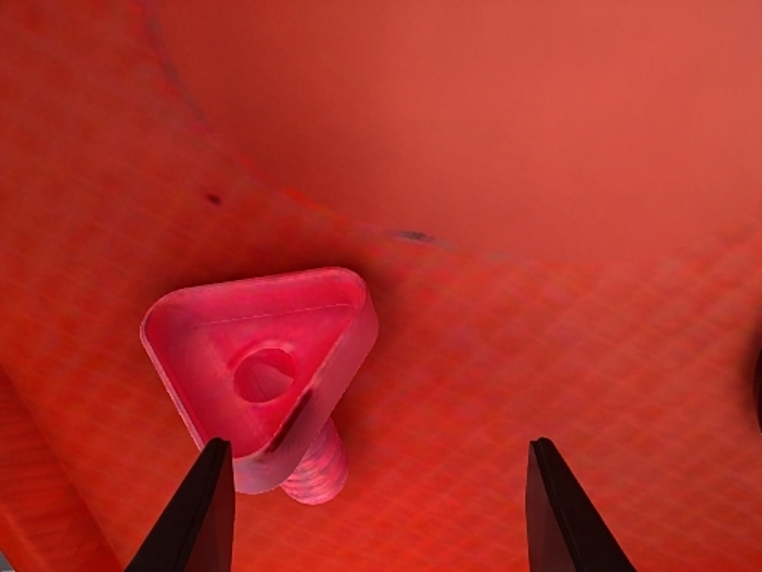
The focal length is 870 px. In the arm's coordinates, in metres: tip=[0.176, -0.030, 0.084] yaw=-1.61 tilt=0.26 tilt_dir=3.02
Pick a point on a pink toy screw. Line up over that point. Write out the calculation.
Pink toy screw: at (283, 374)
Spot straight below the gripper: (387, 224)
Error right in the picture ≈ -0.022 m
Error up in the picture ≈ -0.034 m
Picture right, in the arm's axes = (cos(yaw), sin(yaw)) = (cos(-1.61), sin(-1.61)) = (-0.039, -0.999)
Picture up, in the arm's axes = (-sin(yaw), cos(yaw)) = (0.999, -0.039)
Move = error right × picture right + error up × picture up = -0.022 × (-0.039, -0.999) + (-0.034) × (0.999, -0.039) = (-0.033, 0.023) m
New position = tip + move = (0.176, -0.030) + (-0.033, 0.023) = (0.143, -0.007) m
Distance to move = √((-0.033)² + 0.023²) = 0.040 m
Lined up before the move (within 0.02 m)? 0.040 ≥ 0.02, so no
